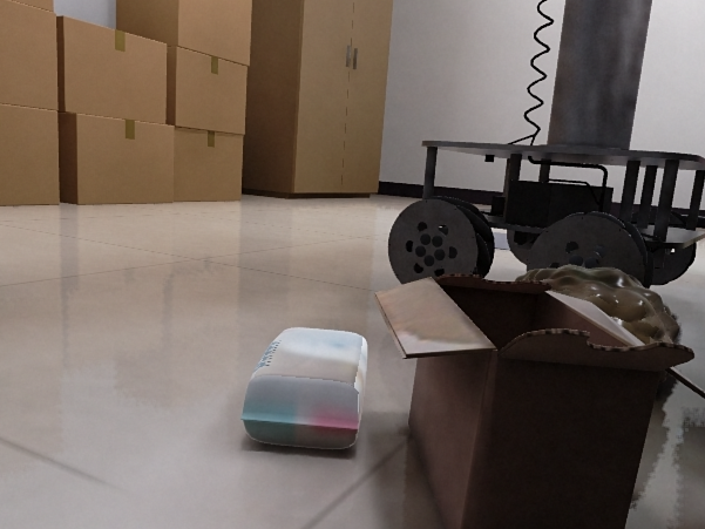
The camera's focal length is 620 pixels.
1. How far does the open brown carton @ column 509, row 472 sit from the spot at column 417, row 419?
17.9 centimetres
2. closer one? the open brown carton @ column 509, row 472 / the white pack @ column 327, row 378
the open brown carton
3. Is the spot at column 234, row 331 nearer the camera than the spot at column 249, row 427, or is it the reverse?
the spot at column 249, row 427
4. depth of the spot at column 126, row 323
87.4 centimetres
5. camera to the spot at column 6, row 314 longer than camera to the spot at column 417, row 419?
yep
